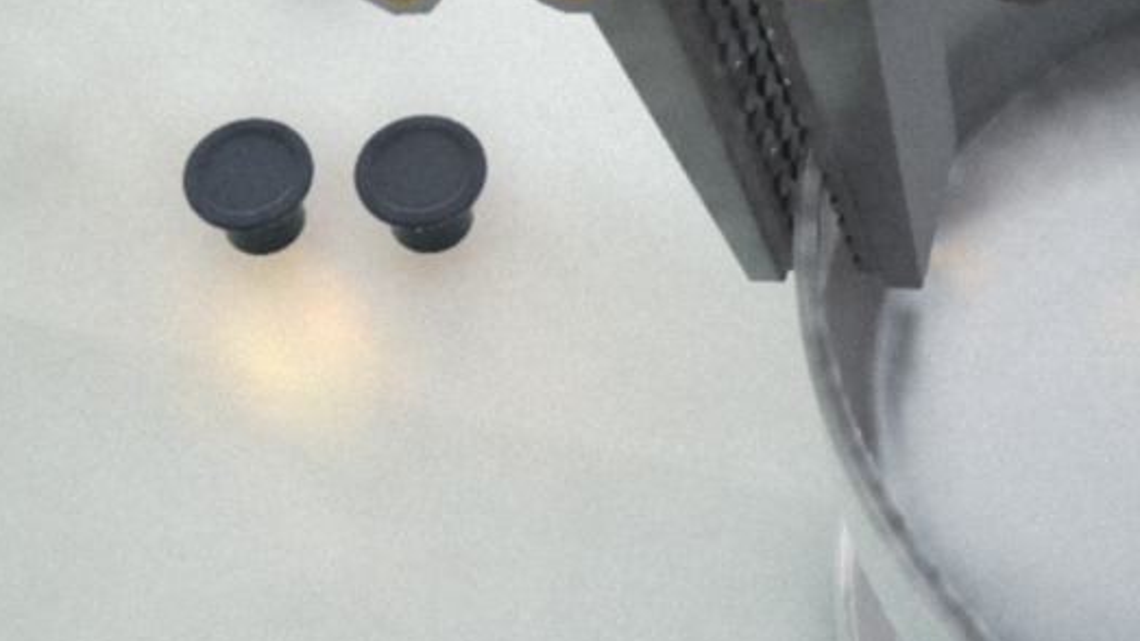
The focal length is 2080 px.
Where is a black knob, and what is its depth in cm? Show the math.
Location: (223, 179)
Edges: (207, 134), (302, 229)
Size in the image = √((302 - 207)² + (229 - 134)²) = 134 px
Real size ≈ 2.5 cm
Depth = focal length · real size / size in the image = 2080 · 2.5 / 134 = 38.8 cm
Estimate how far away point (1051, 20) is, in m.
0.28
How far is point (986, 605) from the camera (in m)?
0.25
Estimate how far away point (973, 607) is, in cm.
24.8
